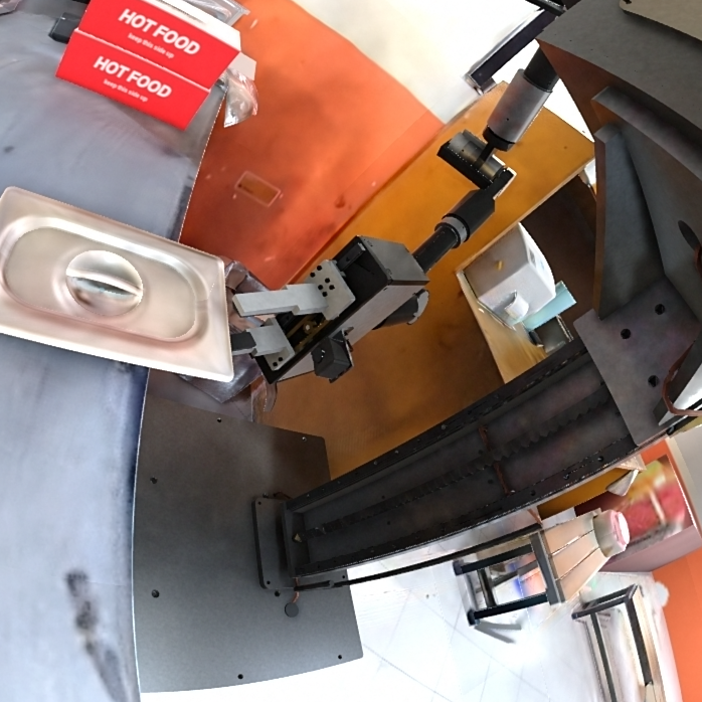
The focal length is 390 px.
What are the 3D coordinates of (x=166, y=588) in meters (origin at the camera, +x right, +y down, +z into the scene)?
(-0.278, 0.360, 0.474)

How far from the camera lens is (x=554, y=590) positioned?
1.143 m

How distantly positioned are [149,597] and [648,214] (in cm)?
73.1

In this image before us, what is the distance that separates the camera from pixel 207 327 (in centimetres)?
24.7

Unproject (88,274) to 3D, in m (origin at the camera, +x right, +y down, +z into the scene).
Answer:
(-0.159, -0.045, 0.198)

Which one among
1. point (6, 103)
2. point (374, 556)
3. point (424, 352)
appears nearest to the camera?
point (6, 103)

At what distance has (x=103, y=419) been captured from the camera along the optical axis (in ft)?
0.583

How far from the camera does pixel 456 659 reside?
1.180m

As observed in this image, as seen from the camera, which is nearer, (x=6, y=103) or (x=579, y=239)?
(x=6, y=103)

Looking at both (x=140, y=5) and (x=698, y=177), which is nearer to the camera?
(x=698, y=177)

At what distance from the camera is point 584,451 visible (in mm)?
362

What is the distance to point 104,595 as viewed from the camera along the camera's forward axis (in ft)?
0.424

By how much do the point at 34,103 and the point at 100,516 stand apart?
1.194ft

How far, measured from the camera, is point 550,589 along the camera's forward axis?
3.793ft

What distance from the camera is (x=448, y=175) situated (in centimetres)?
88.6

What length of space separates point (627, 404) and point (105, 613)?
397 millimetres

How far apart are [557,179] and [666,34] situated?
0.594 metres
